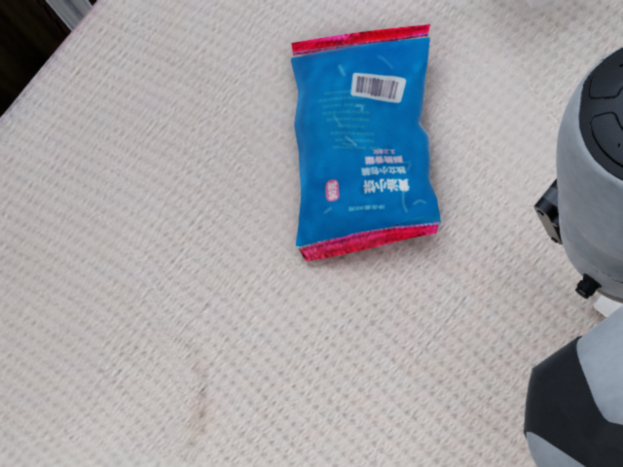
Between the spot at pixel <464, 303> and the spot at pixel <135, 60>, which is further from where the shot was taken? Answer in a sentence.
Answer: The farther one is the spot at pixel <135, 60>.
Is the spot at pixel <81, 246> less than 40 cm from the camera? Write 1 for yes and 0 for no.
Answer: 0
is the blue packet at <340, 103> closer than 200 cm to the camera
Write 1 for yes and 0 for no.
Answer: 1
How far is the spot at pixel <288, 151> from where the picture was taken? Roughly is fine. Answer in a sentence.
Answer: It's 89 cm away.
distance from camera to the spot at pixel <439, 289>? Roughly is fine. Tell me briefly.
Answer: 83 cm.
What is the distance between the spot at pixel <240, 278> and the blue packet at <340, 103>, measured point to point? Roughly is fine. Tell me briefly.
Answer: Straight line: 17 cm.
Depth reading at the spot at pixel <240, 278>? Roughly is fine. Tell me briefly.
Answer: Estimated at 87 cm.
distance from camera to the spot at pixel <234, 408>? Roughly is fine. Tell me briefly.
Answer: Roughly 84 cm.
